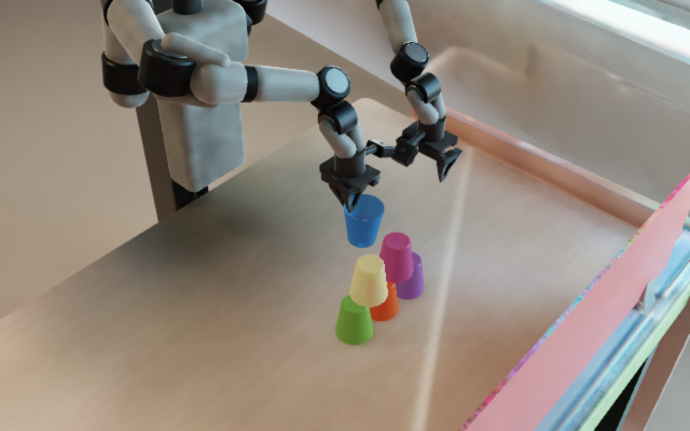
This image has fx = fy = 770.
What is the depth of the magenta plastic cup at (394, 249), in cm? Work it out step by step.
Physical size ≈ 10.7 cm
Opposite edges: (393, 231), (398, 283)
Size in the image = √((398 − 393)² + (283 − 231)²) = 52 px
Depth = focal length × physical size ÷ size in the image = 770 × 10.7 ÷ 52 = 158.4 cm
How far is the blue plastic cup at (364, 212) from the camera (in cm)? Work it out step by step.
Physical size ≈ 10.4 cm
Opposite edges: (364, 193), (364, 247)
Size in the image = 247 − 193 = 54 px
Depth = focal length × physical size ÷ size in the image = 770 × 10.4 ÷ 54 = 148.3 cm
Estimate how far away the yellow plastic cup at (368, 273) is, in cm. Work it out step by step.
Physical size ≈ 10.6 cm
Opposite edges: (368, 254), (368, 307)
Size in the image = 307 − 254 = 53 px
Depth = focal length × physical size ÷ size in the image = 770 × 10.6 ÷ 53 = 154.0 cm
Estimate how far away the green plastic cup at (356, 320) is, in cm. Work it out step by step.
Physical size ≈ 6.7 cm
Opposite edges: (337, 320), (370, 320)
Size in the image = 370 − 337 = 33 px
Depth = focal length × physical size ÷ size in the image = 770 × 6.7 ÷ 33 = 156.3 cm
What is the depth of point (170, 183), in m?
1.85
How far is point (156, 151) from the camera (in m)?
1.81
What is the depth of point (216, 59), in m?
1.22
